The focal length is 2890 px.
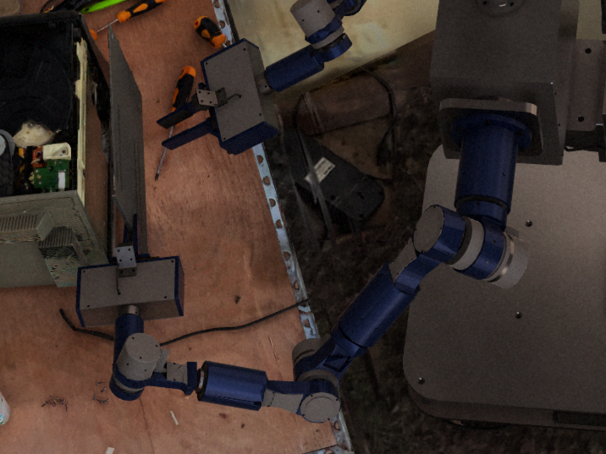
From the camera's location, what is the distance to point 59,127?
430.1 centimetres

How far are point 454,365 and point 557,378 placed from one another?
180 mm

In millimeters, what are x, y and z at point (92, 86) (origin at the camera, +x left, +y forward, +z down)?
(328, 4505, -219)

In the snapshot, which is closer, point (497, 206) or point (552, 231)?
point (497, 206)

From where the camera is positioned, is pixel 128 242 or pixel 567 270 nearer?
pixel 128 242

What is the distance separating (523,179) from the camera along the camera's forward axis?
16.916 ft

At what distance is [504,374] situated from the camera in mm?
5002

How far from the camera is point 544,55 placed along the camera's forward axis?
163.48 inches

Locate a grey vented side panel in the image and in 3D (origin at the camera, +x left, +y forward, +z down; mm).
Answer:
(132, 200), at (258, 4382, -40)

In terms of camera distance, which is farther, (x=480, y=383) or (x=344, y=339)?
(x=480, y=383)

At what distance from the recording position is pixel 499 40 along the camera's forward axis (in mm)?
4173

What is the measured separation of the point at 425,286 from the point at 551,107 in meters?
0.946

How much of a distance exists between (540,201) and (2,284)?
110.2 cm

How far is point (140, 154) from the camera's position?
4.510m

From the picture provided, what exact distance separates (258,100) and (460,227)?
0.434 m

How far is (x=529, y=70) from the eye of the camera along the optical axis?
4.145 m

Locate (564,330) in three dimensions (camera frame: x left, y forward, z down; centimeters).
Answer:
(-45.4, 502.3, 17.9)

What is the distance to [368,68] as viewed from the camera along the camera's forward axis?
18.387 ft
